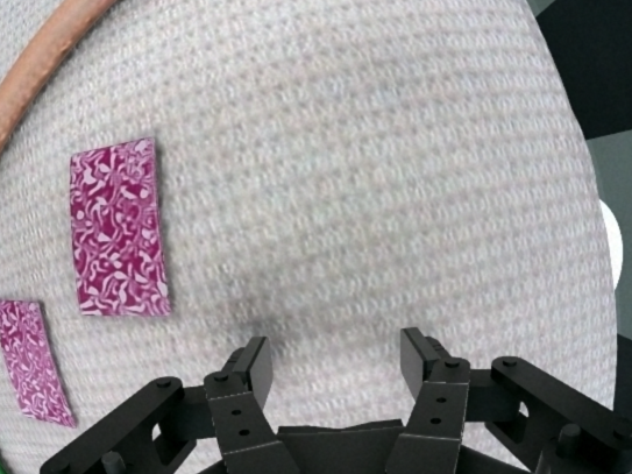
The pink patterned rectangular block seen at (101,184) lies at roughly 155 mm from the camera.
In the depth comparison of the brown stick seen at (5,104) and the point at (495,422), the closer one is the point at (495,422).
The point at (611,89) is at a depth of 209 mm.
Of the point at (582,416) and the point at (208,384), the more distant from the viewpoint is the point at (208,384).
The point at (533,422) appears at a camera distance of 72 mm.
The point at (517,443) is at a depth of 79 mm.
